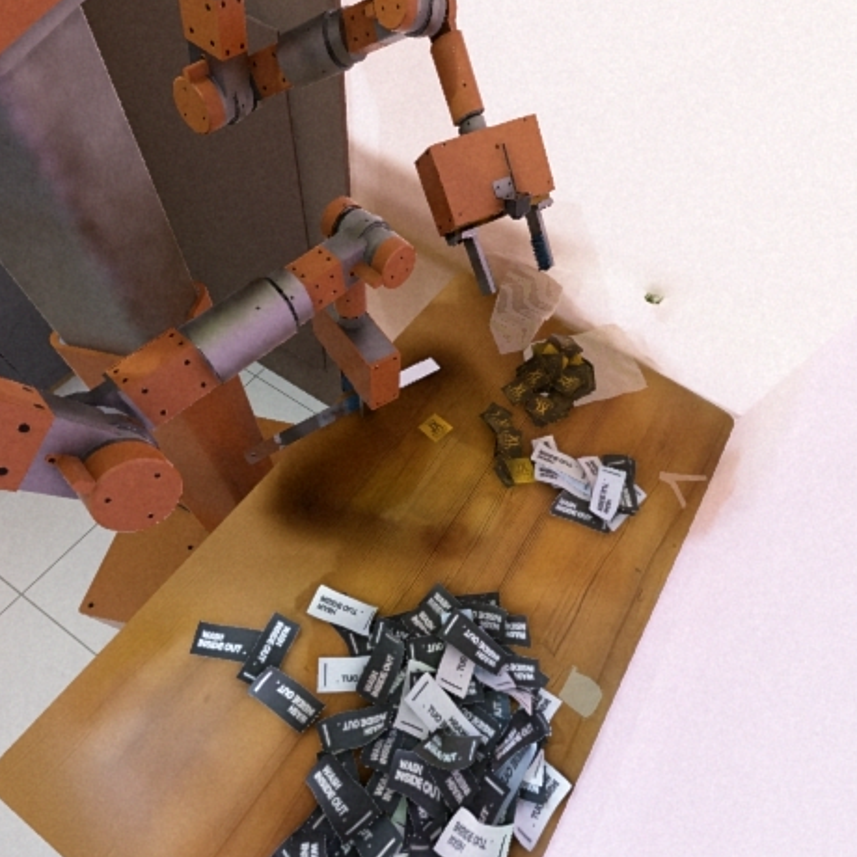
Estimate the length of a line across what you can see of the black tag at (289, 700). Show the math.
Physical size ~ 8.0 cm
Edge pixels: (258, 676), (312, 718)
Size in the image = sqrt((312 - 258)**2 + (718 - 676)**2) = 68 px
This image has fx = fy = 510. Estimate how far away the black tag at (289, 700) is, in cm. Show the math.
Distance from the camera = focal length * physical size / size in the image = 510 * 8.0 / 68 = 60.0 cm
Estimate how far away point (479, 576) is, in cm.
68.0
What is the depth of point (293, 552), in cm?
67.3
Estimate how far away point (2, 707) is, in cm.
121.1
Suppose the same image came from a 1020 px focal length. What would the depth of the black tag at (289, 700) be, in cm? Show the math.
Distance from the camera = focal length * physical size / size in the image = 1020 * 8.0 / 68 = 120.0 cm
